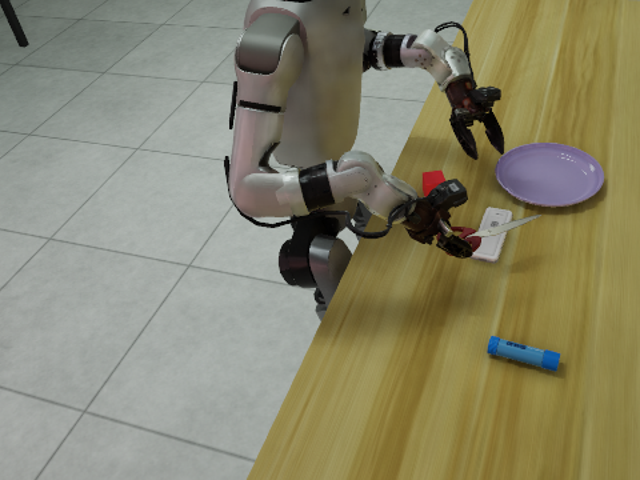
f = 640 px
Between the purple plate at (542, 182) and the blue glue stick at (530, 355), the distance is 430 millimetres.
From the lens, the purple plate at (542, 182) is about 1201 millimetres away.
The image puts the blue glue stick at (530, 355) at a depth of 892 millimetres.
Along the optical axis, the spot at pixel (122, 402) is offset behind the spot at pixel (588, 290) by 838 millimetres.
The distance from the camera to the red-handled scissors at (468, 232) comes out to 1007 millimetres.
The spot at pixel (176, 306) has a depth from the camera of 2090 millimetres.
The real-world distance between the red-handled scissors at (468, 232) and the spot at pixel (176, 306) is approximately 1308 millimetres.
